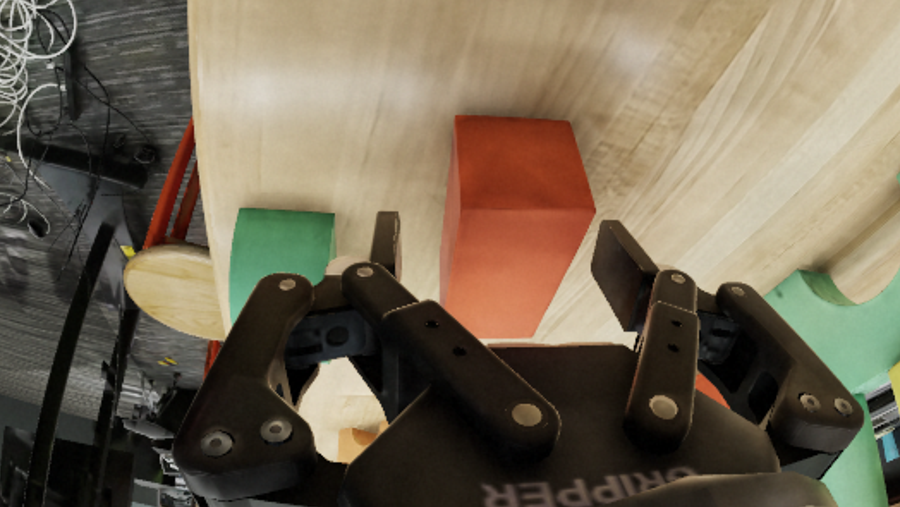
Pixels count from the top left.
Q: 0.01 m forward along the gripper axis — would that still leave it short of the spot at (888,260)?
A. No B. Yes
A: B
Q: is the spot at (820,238) on the gripper's right side
A. Yes B. No
A: A
Q: need to line the fingers up with the spot at (722,258), which way, left or right?
A. left B. right
A: B
Q: Sideways and up-down adjustment to point the claw at the spot at (888,260)?
A. left: 0.27 m; up: 0.03 m B. right: 0.27 m; down: 0.03 m C. left: 0.27 m; down: 0.03 m D. right: 0.27 m; up: 0.03 m
A: B
Q: Estimate how much forward motion is left before the fingertips draw level with the spot at (722,258).
A. 0.02 m B. 0.04 m
A: A
